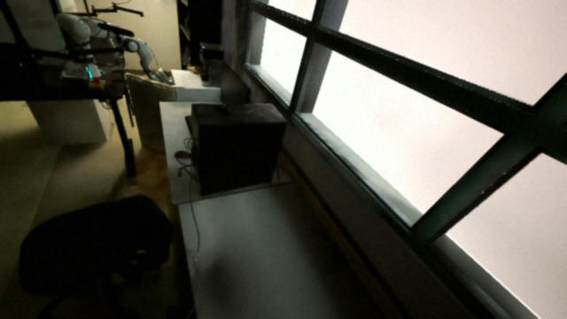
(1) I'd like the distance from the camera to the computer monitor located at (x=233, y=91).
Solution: 1.57 metres
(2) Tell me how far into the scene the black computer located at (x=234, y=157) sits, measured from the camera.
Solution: 1.17 metres
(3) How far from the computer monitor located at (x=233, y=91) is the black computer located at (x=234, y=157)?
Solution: 0.64 metres
